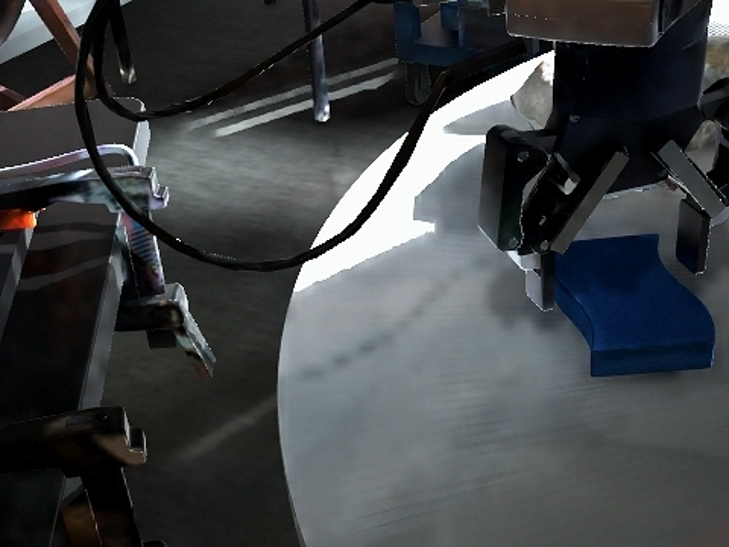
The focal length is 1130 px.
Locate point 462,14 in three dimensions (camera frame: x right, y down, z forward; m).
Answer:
(0.214, -0.567, 2.486)

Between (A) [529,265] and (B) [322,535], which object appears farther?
(A) [529,265]

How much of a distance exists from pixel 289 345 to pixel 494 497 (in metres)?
0.165

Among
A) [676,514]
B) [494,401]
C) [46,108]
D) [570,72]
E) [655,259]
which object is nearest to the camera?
[676,514]

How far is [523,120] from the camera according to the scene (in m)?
0.853

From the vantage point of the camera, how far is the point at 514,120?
0.855 metres

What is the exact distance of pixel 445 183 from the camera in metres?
0.782

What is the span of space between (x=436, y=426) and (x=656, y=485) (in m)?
0.110

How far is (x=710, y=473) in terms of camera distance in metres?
0.526

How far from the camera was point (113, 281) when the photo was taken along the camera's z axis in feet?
1.954

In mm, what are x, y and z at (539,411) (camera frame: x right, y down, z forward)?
(88, 69, 572)

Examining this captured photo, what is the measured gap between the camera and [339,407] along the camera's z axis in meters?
0.588

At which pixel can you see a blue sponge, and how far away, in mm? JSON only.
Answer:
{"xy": [653, 327], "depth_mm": 594}

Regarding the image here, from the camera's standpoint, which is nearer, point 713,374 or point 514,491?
point 514,491

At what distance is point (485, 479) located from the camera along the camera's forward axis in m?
0.535

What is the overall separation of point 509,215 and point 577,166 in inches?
1.66

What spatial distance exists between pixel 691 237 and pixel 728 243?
0.253ft

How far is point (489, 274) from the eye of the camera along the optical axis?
0.681 m
